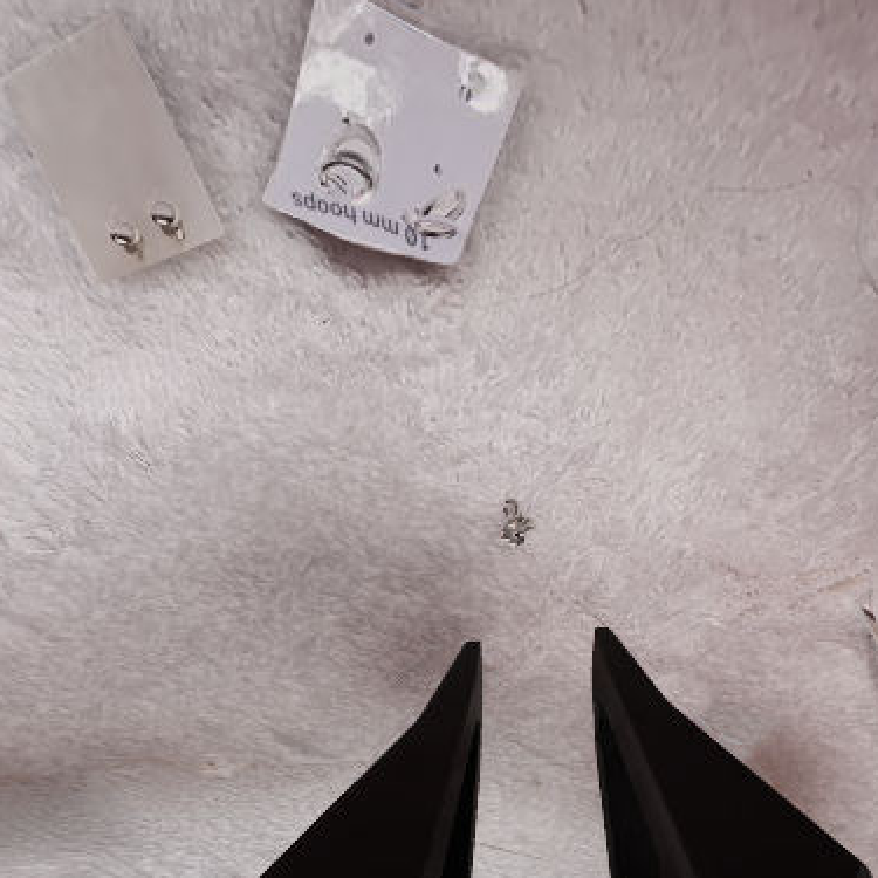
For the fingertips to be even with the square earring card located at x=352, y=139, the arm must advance 49 mm.
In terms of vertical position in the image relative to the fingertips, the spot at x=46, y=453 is further up.
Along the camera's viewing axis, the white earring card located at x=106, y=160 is 141 mm out.
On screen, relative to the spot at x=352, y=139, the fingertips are lower.
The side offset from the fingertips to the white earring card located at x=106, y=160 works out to 84 mm to the left.
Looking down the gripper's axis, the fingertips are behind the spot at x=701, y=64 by 60 mm.
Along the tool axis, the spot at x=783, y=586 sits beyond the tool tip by 53 mm.
